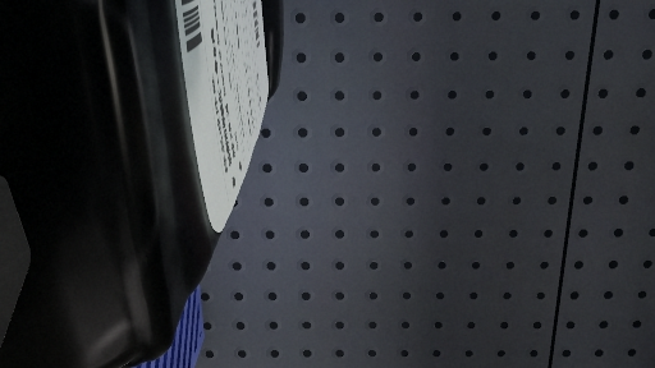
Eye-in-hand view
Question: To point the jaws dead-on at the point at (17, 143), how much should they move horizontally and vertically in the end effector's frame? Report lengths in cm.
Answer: Left: 5.2 centimetres, up: 0.1 centimetres

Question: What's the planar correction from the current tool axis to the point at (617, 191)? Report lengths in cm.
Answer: Right: 20.1 centimetres, down: 17.3 centimetres

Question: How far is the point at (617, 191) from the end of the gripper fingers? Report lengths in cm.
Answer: Approximately 38.7 centimetres

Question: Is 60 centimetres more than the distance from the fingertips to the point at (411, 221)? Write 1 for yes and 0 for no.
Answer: 1

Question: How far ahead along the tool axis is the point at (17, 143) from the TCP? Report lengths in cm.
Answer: Approximately 1.8 centimetres

